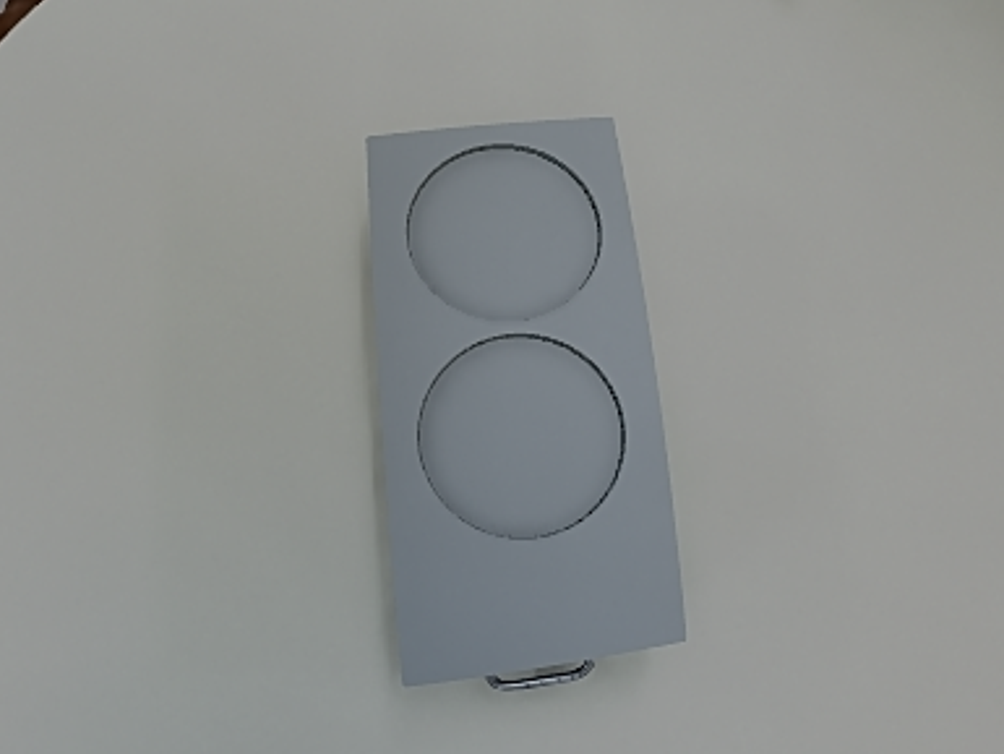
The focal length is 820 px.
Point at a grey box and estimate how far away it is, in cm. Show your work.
Pixel: (512, 543)
Edges: (381, 418), (659, 393)
Size in pixels = sqrt((659 - 381)^2 + (418 - 393)^2) = 279 px
Actual size ≈ 12.1 cm
Depth = focal length * actual size / size in pixels = 820 * 12.1 / 279 = 35.6 cm
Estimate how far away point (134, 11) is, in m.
0.466
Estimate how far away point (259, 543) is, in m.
0.404
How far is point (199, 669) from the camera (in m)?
0.392
